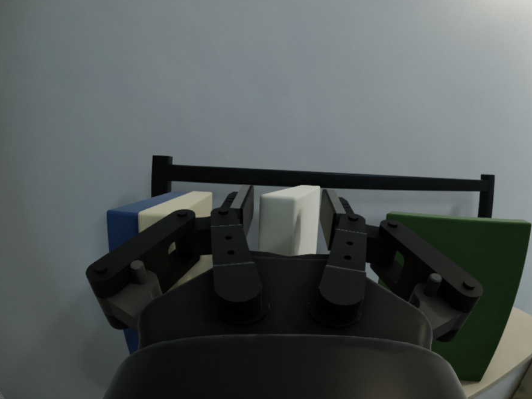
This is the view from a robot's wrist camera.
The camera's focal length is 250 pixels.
How far are the fingers' ends from the spot at pixel (x=131, y=50)? No need to be exact. 0.36 meters
Approach-axis distance from fingertips to the spot at pixel (x=139, y=10), please. No need to be exact. 0.24 meters
Along the approach direction, how far is the spot at pixel (x=107, y=192) past the fingertips? No need to be exact. 0.15 meters
Which way to the spot at pixel (x=107, y=192) from the tool tip, left or right? left
Compute the lateral displacement of the spot at pixel (x=139, y=10) from the center of the fingertips. No need to be exact. 0.25 meters left
Where is the spot at pixel (x=139, y=10) vertically relative to where my hand is pointing, in the wrist camera image? No need to be exact. 0.23 meters up
